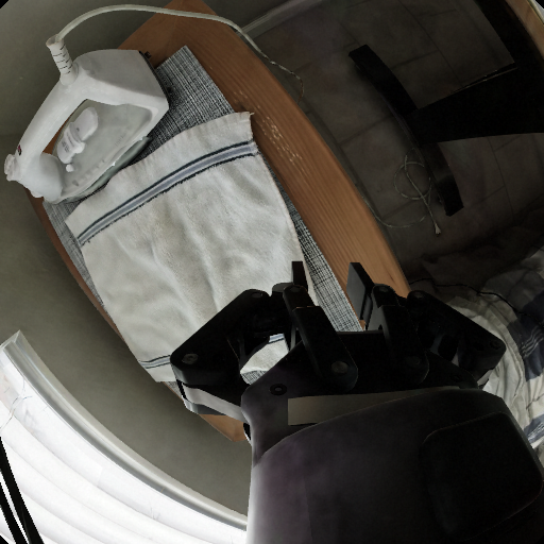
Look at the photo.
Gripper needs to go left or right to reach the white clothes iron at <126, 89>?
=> left
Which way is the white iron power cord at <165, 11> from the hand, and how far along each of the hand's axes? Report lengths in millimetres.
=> 117 mm to the left, 205 mm up and 27 mm forward, relative to the hand.
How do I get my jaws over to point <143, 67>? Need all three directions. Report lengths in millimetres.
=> Should be 169 mm to the left, 185 mm up and 96 mm forward.
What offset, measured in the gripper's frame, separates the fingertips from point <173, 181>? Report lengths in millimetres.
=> Shift 152 mm to the left, 54 mm up and 132 mm forward.
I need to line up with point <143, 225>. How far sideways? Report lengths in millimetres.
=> 194 mm to the left or so.
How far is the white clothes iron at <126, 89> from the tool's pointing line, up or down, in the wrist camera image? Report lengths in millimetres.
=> About 150 mm up.
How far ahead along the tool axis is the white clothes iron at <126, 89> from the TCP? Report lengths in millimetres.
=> Roughly 56 mm.
